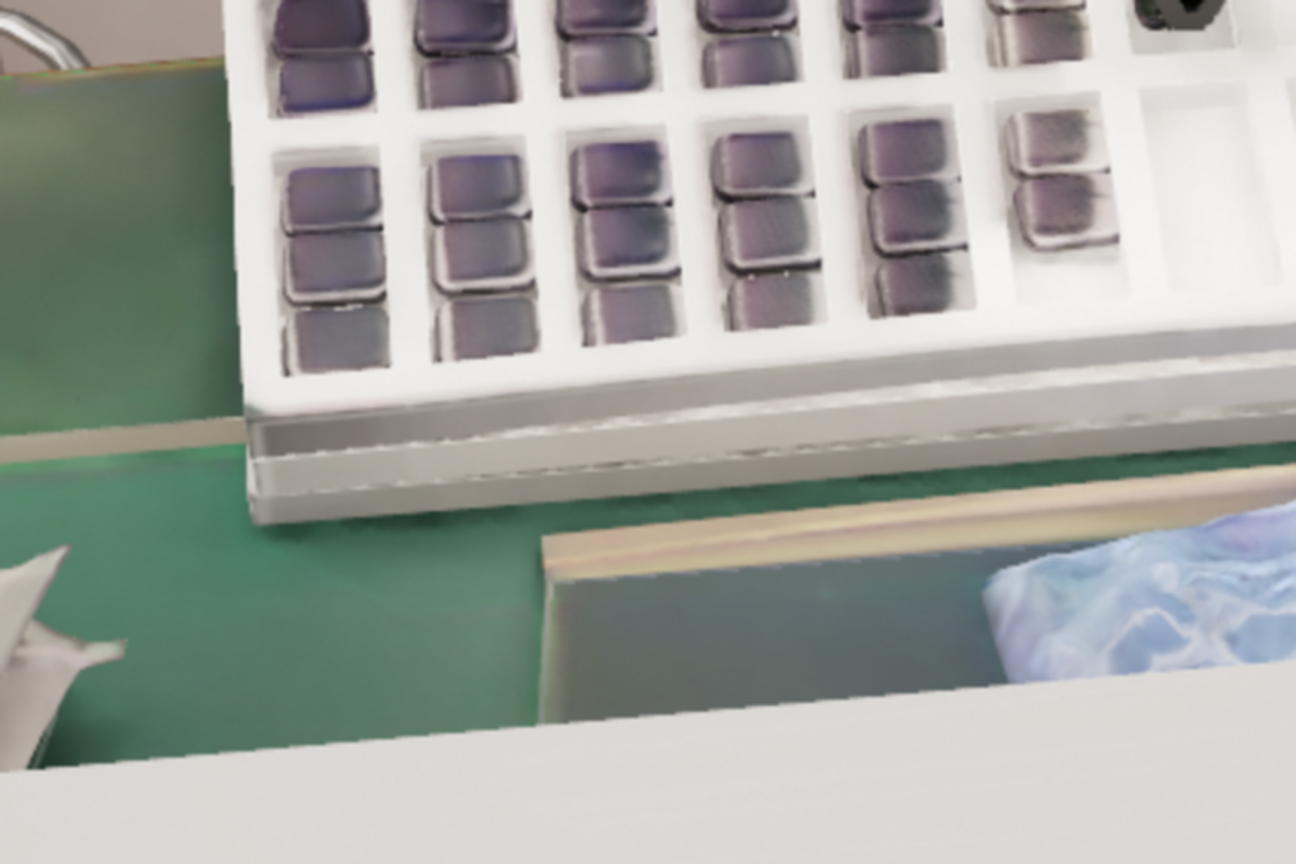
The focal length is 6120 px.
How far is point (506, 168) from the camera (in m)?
2.611
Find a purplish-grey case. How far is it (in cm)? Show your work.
Pixel: (752, 159)
Opposite edges: (711, 167), (814, 167)
Size in pixels = 814 − 711 = 103 px
True size ≈ 4.4 cm
Depth = focal length × true size / size in pixels = 6120 × 4.4 / 103 = 261.4 cm
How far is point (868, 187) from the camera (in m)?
2.600
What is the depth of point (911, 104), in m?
2.621
